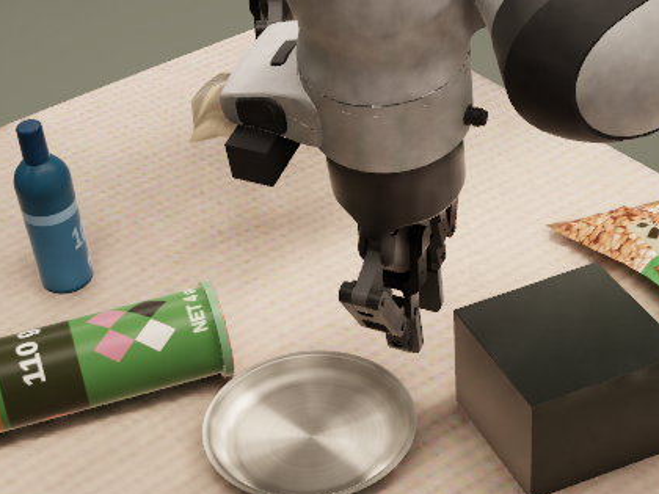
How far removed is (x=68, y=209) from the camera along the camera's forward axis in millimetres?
1040

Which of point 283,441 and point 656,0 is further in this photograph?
point 283,441

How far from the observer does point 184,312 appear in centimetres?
95.4

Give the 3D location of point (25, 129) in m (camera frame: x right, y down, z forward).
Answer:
(-0.218, -0.085, 1.004)

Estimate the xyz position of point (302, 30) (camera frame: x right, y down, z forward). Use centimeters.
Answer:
(-1.3, -10.5, 67.9)

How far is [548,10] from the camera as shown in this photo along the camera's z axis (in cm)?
57.4

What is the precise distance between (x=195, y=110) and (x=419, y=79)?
15.38 inches

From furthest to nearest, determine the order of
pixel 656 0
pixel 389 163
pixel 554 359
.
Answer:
pixel 554 359 > pixel 389 163 > pixel 656 0

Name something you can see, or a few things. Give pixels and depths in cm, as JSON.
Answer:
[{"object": "blue bottle", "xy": [60, 217], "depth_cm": 103.7}, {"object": "black box", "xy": [535, 353], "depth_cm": 86.4}, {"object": "metal plate", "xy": [347, 424], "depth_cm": 94.2}]

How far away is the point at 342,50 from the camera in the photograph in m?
0.661

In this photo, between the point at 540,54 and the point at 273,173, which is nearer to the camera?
the point at 540,54

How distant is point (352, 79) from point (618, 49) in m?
0.147

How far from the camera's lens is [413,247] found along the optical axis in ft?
2.560

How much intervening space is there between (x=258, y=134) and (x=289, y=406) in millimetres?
274

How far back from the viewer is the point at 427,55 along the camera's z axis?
66.8cm

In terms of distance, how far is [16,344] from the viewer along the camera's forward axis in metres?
0.938

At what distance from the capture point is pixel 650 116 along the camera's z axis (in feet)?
1.959
